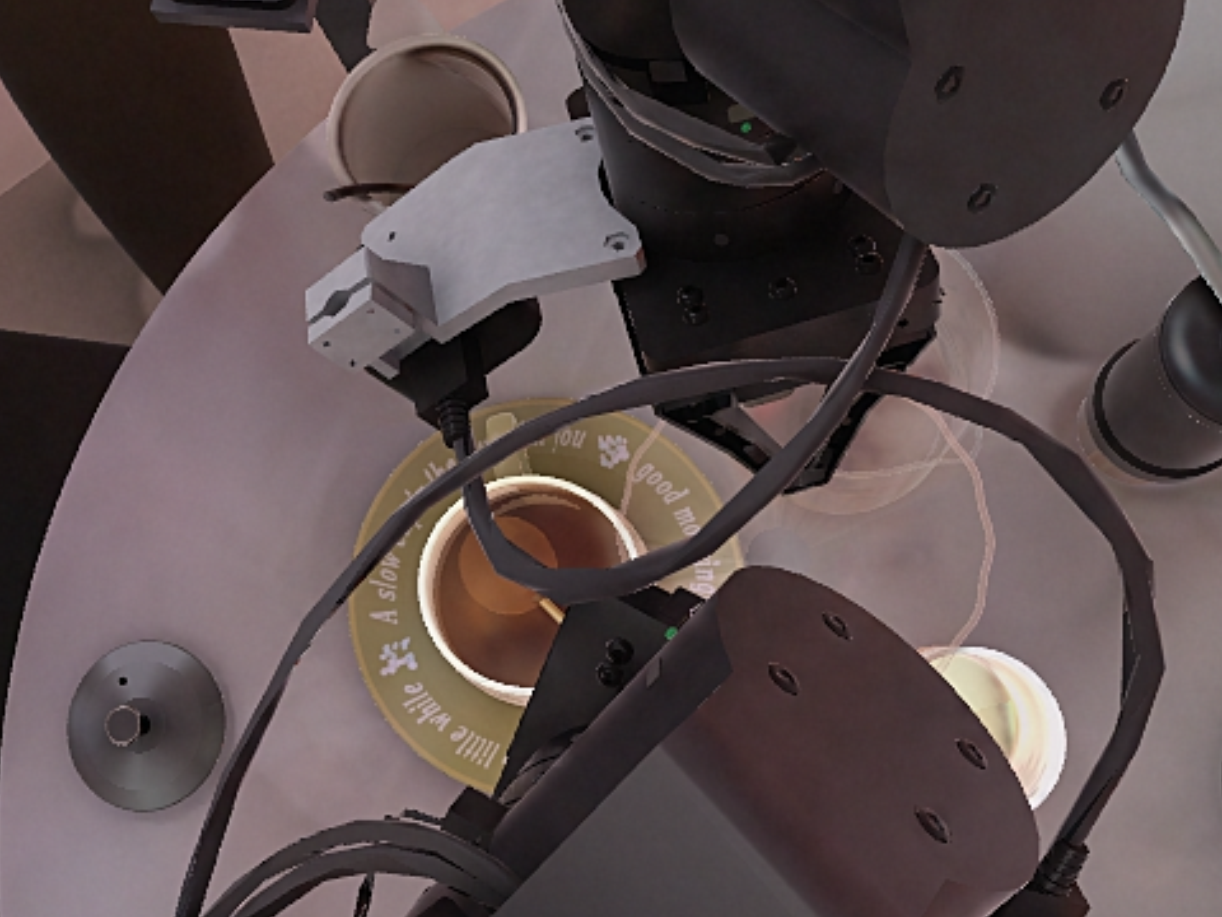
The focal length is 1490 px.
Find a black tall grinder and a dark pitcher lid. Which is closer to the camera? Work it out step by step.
Black tall grinder: pixel (1192, 355), depth: about 47.6 cm
Dark pitcher lid: pixel (138, 696), depth: about 65.8 cm
Comparison: 47.6 < 65.8
Answer: black tall grinder
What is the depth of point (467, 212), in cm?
35.8
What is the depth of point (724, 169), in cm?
24.9
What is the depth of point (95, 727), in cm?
66.1
